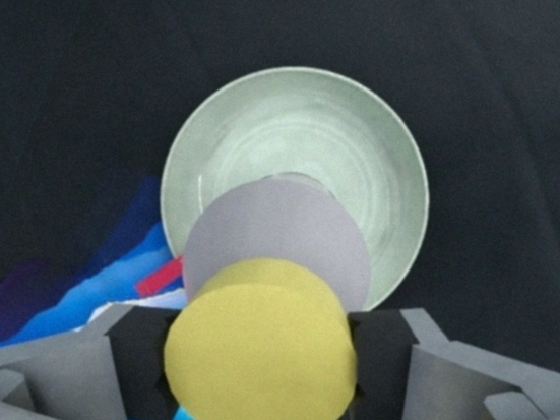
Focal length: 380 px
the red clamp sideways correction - 86 mm left
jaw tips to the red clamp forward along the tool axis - 187 mm
